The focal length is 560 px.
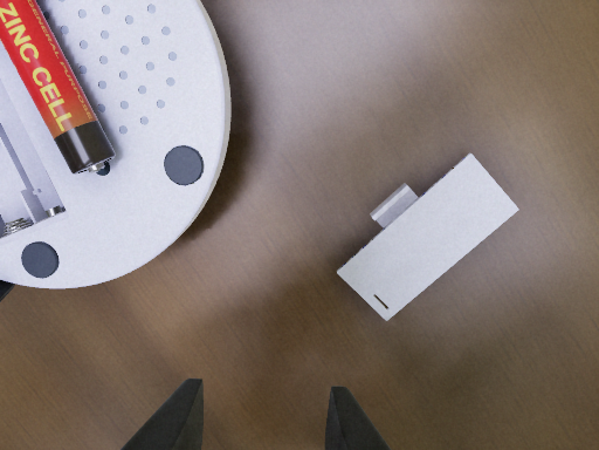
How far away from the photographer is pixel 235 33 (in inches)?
6.42

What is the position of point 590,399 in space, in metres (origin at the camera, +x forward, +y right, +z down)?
(0.184, 0.095, 0.057)

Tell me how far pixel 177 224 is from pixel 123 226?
0.51 inches

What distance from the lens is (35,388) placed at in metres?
0.19

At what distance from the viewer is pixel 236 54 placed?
6.47 inches

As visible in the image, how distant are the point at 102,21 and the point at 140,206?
0.04 meters

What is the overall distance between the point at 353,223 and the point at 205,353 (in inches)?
2.58

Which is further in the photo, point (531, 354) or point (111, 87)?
point (531, 354)

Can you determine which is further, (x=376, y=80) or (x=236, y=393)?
(x=236, y=393)

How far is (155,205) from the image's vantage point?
132 mm

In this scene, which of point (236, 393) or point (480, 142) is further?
point (236, 393)

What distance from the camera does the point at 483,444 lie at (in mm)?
189

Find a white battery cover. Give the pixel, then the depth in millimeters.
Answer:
(466, 197), 167 millimeters

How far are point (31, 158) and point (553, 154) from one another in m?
0.15

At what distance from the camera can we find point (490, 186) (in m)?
0.17

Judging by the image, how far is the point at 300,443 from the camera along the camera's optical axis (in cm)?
19.2

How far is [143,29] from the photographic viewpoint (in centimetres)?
12.3

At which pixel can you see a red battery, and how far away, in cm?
[57, 108], 11.7 cm

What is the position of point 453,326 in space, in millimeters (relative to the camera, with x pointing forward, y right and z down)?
(180, 49, 32)
